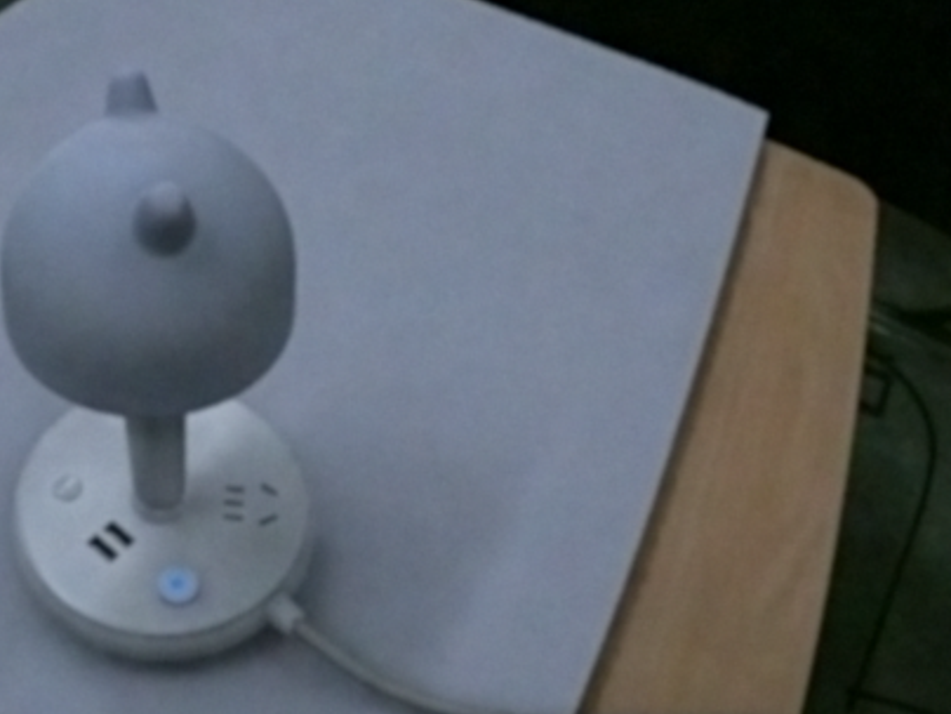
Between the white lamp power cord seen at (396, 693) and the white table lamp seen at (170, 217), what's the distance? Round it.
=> Looks like 21 centimeters.
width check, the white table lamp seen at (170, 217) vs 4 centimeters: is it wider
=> Yep
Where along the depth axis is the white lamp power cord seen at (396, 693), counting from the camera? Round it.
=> Roughly 34 centimeters.
